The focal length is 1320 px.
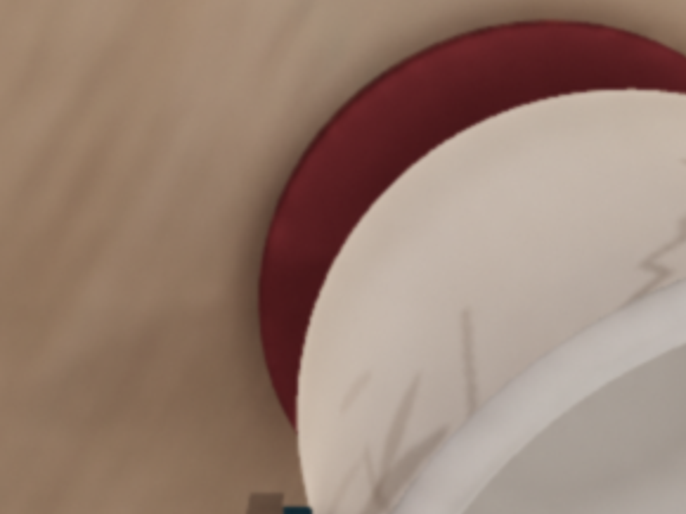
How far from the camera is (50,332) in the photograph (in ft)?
0.725

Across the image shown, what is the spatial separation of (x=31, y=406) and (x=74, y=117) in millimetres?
51

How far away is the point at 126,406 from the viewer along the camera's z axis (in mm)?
227

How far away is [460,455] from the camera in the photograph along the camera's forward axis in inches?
3.99

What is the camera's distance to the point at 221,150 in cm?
21.3

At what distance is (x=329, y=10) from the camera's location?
20.7 centimetres

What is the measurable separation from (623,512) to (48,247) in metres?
0.102

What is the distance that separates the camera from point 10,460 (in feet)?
0.748

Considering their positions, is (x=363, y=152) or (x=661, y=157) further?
(x=363, y=152)

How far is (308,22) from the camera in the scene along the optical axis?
20.8 cm

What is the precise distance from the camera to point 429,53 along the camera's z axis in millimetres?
206

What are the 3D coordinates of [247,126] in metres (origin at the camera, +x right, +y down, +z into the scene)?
(-0.015, -0.021, 0.212)

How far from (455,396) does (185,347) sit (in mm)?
118

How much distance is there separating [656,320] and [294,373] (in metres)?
0.128

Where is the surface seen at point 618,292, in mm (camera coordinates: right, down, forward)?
(22, 3, 107)

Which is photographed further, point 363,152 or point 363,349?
point 363,152

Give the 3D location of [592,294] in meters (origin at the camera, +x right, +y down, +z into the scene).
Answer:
(0.021, 0.003, 0.109)

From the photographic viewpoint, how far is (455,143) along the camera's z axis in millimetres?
166

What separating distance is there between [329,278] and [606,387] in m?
0.061

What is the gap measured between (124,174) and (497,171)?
83mm
